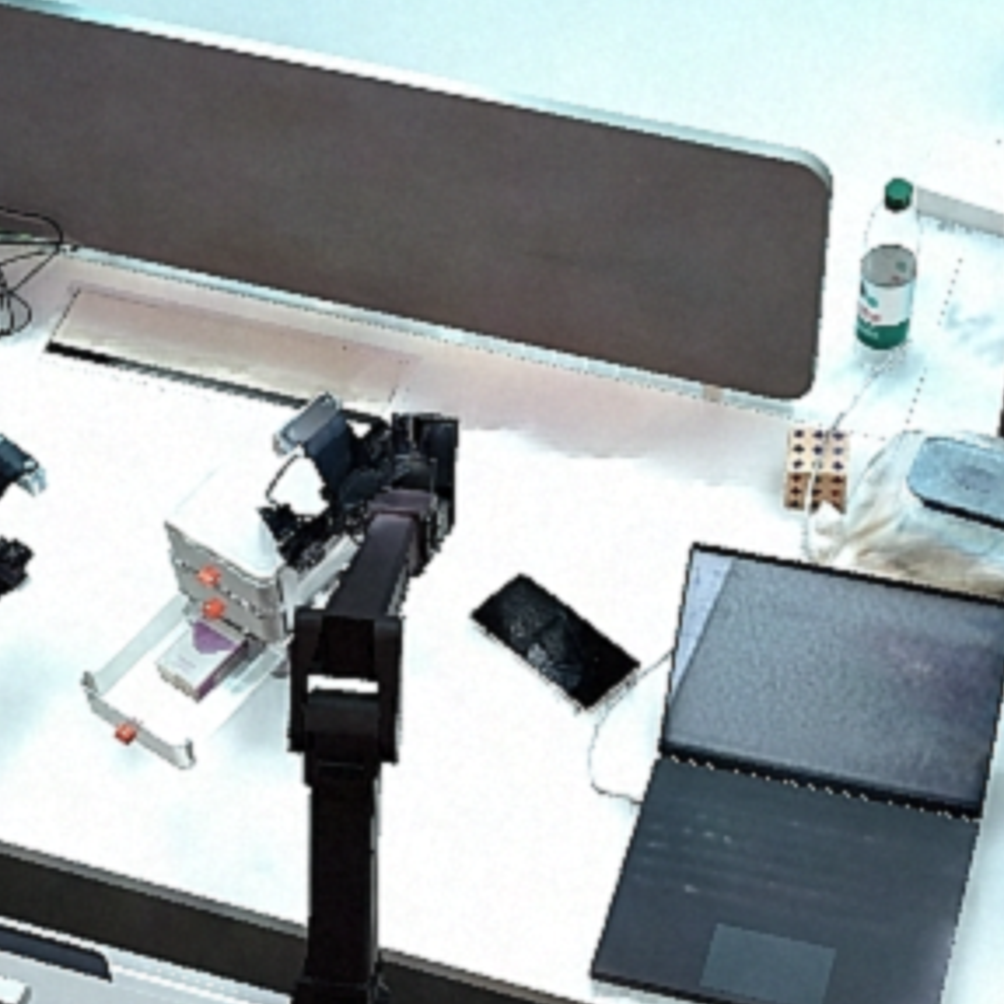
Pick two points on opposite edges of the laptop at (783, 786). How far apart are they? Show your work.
Real span ≈ 29.8 cm
Endpoints: (658, 758), (978, 830)
Apparent span = sqrt((978 - 658)^2 + (830 - 758)^2) = 328 px
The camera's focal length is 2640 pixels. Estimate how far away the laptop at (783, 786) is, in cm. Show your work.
Depth = focal length * real span / apparent span = 2640 * 29.8 / 328 = 239.9 cm
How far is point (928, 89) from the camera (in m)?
2.957
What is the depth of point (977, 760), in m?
2.379
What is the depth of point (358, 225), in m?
2.671
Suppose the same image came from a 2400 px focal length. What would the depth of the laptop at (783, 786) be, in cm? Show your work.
Depth = focal length * real span / apparent span = 2400 * 29.8 / 328 = 218.0 cm
